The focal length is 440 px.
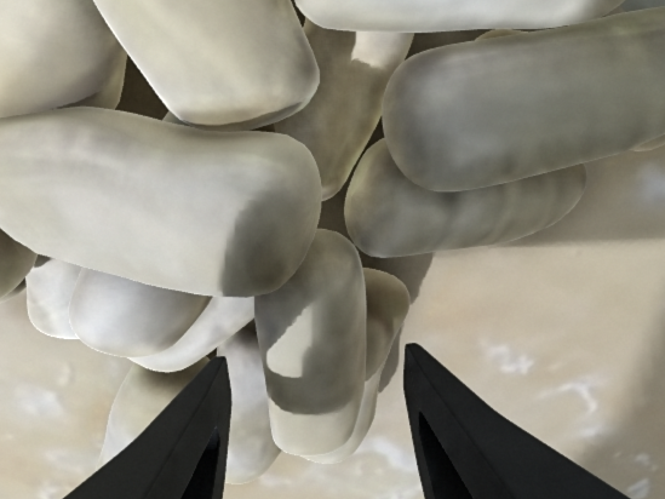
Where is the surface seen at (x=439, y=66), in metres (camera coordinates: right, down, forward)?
(0.019, -0.032, 0.072)

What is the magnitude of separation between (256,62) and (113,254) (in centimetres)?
4.1

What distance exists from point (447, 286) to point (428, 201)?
66 millimetres

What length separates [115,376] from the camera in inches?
6.31

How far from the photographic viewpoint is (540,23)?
7.1 centimetres

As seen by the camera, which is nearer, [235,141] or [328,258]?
[235,141]

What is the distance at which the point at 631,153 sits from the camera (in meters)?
0.129

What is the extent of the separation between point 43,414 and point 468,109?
178 mm

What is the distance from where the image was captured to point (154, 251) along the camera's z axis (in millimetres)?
73

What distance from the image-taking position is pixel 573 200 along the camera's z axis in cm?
11.2

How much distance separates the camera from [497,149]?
0.247ft

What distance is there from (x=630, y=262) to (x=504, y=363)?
5.7 centimetres

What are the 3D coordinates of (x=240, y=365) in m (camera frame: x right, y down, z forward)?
(-0.026, 0.031, 0.130)

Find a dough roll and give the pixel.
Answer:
(308, 397)

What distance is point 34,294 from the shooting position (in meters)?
0.112

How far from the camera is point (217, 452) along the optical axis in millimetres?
96

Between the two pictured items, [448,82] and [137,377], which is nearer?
[448,82]
